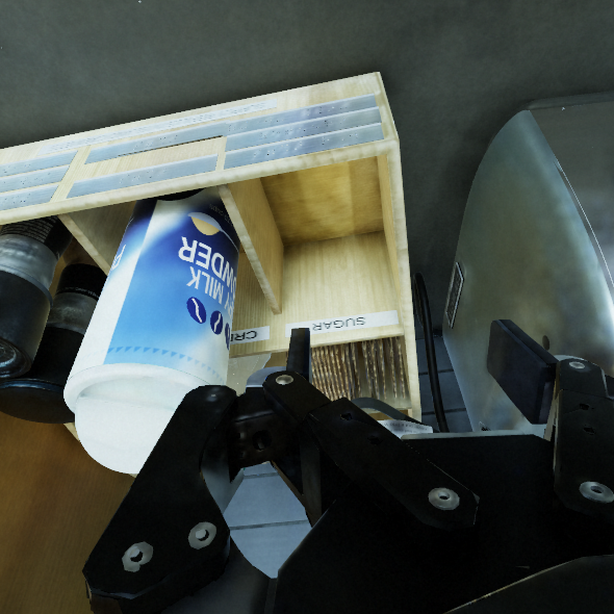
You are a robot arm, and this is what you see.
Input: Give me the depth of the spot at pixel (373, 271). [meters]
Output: ~0.343 meters
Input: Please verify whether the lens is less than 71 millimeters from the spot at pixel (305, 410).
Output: no
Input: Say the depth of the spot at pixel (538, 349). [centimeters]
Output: ~13.5 centimeters
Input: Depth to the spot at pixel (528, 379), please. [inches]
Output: ~5.3 inches
